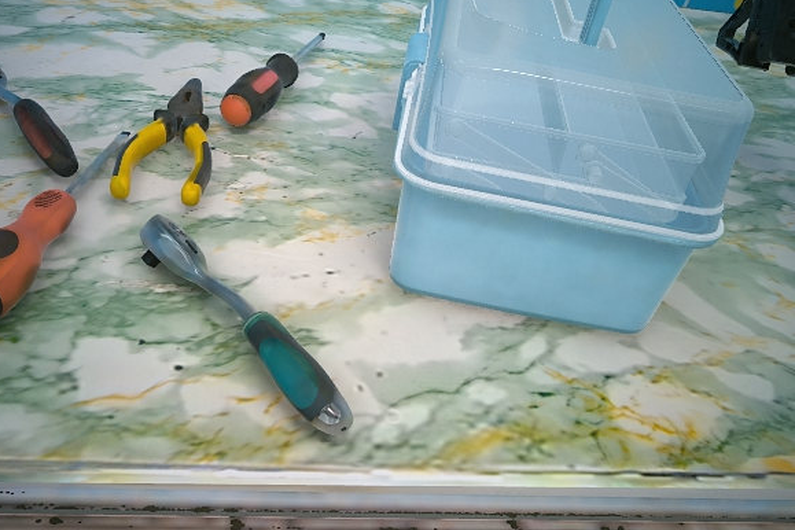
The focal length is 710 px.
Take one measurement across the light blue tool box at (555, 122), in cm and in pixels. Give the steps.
Actual size ≈ 17.1 cm
Opposite edges: (398, 92), (736, 157)
Size in pixels = √((736 - 398)² + (157 - 92)²) = 344 px
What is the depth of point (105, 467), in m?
0.27
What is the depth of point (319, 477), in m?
0.28
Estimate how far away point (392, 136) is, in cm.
51.2
